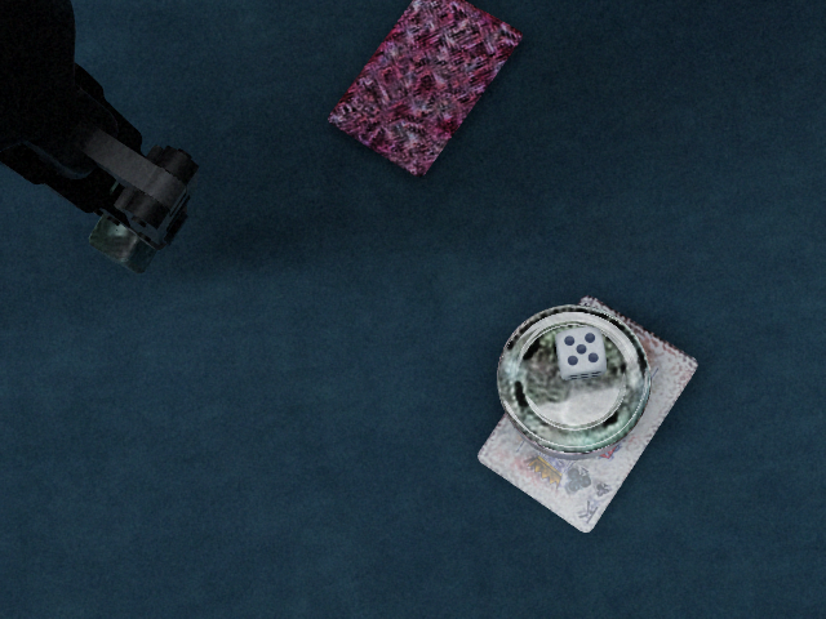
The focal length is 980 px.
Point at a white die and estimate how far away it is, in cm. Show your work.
Pixel: (587, 344)
Endpoints: (576, 327), (585, 378)
Span in pixels = sqrt((585 - 576)^2 + (378 - 327)^2) = 52 px
True span ≈ 2.0 cm
Depth = focal length * true span / span in pixels = 980 * 2.0 / 52 = 37.7 cm
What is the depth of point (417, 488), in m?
0.42
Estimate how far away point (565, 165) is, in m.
0.45
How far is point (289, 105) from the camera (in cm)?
47.2
